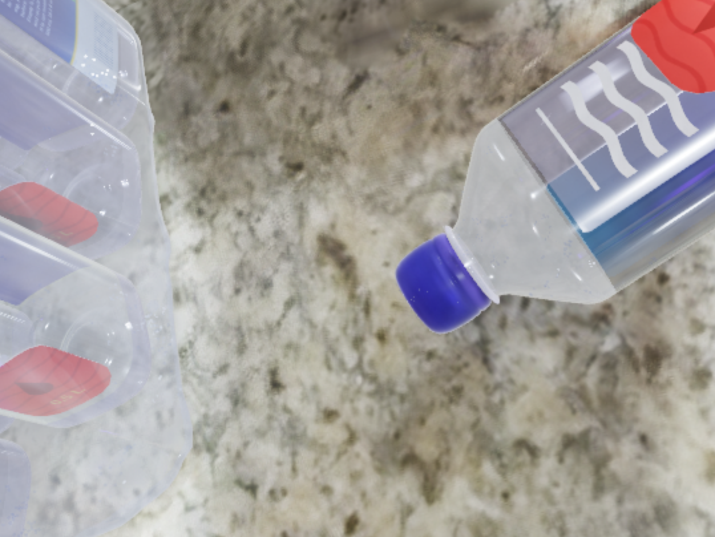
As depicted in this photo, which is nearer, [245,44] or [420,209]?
[420,209]

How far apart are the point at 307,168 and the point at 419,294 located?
0.369ft

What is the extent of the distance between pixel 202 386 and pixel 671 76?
0.712 ft

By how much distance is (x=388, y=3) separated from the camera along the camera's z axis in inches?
15.79

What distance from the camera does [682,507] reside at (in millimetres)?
290

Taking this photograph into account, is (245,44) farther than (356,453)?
Yes

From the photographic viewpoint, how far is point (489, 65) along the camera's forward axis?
0.370 meters

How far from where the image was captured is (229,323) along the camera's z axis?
0.384 m

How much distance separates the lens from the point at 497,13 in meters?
0.376

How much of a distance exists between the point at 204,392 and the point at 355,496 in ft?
0.268

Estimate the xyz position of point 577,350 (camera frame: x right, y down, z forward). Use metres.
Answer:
(0.076, 0.028, 0.319)

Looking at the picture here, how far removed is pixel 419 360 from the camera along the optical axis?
0.343 meters

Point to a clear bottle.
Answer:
[667, 112]

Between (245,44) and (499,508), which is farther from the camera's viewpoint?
(245,44)

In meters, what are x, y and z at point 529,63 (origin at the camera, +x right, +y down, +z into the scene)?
(0.067, -0.080, 0.363)

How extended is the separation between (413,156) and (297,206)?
54 millimetres

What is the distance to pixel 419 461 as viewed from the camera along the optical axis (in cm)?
33.1

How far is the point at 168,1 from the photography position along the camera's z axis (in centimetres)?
45.9
